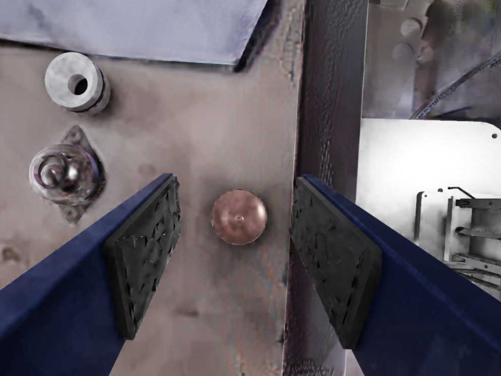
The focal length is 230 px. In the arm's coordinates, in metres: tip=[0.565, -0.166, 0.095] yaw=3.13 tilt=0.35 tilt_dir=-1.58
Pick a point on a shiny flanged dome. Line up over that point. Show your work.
Shiny flanged dome: pixel (76, 186)
Going straight down, the gripper lands at: (235, 205)
Error right in the image ~ -0.073 m
Error up in the image ~ 0.007 m
Image right, in the arm's axes = (cos(yaw), sin(yaw)) = (cos(3.13), sin(3.13)) = (-1.000, 0.012)
Image up, in the arm's axes = (-sin(yaw), cos(yaw)) = (-0.012, -1.000)
Move = error right * image right + error up * image up = -0.073 * (-1.000, 0.012) + 0.007 * (-0.012, -1.000) = (0.073, -0.008) m
Goal = tip + move = (0.565, -0.166) + (0.073, -0.008) = (0.638, -0.174) m
Distance to move = sqrt(0.073**2 + (-0.008)**2) = 0.073 m
Lined up to begin with (within 0.02 m)? 0.073 >= 0.02, so no
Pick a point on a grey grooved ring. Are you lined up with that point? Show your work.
Grey grooved ring: pixel (70, 63)
Going straight down, the gripper lands at: (235, 205)
Error right in the image ~ -0.076 m
Error up in the image ~ 0.064 m
Image right, in the arm's axes = (cos(yaw), sin(yaw)) = (cos(3.13), sin(3.13)) = (-1.000, 0.012)
Image up, in the arm's axes = (-sin(yaw), cos(yaw)) = (-0.012, -1.000)
Move = error right * image right + error up * image up = -0.076 * (-1.000, 0.012) + 0.064 * (-0.012, -1.000) = (0.075, -0.065) m
Goal = tip + move = (0.565, -0.166) + (0.075, -0.065) = (0.640, -0.231) m
Distance to move = sqrt(0.075**2 + (-0.065)**2) = 0.099 m
Lined up (within 0.02 m)? 0.099 >= 0.02, so no
